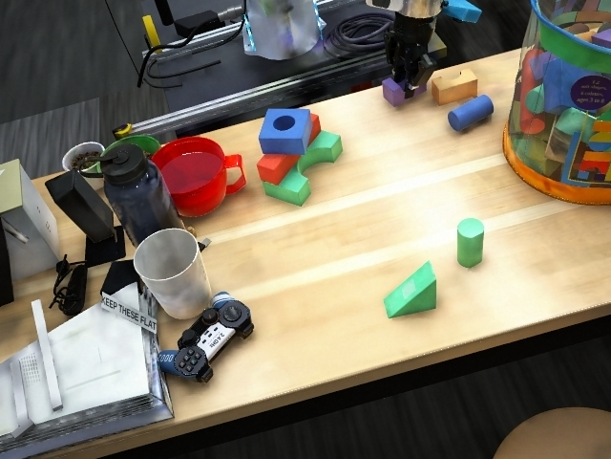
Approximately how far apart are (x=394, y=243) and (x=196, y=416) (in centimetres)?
40.8

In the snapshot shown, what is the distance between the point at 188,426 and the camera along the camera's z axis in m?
0.995

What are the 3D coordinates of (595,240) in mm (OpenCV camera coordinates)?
(442, 17, 1074)

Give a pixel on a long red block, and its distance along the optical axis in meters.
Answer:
(279, 168), 1.190 meters

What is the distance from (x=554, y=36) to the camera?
967 mm

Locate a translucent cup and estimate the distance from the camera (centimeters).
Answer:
[180,278], 101.2 centimeters

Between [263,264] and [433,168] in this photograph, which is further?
[433,168]

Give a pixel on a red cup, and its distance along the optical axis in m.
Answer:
(203,185), 1.219 m

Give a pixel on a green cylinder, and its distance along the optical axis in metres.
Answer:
[470, 227], 1.034 metres

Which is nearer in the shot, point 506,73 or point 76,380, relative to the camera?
point 76,380

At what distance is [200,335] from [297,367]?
5.85 inches

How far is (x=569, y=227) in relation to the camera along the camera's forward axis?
1.098 m

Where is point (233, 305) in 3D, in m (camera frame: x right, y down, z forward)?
(-0.108, 0.113, 1.051)

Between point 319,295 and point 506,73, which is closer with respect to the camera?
point 319,295

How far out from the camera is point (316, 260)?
1.134m

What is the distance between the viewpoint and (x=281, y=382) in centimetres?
100.2

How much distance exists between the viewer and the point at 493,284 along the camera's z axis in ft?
3.451

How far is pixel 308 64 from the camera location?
1.567 meters

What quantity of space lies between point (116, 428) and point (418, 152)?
2.234ft

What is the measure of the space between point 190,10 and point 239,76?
13.28 inches

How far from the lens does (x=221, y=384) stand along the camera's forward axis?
3.327 feet

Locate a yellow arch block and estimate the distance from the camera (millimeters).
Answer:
(469, 84), 1307 millimeters

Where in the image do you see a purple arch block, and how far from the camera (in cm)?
[389,88], 131.3 cm
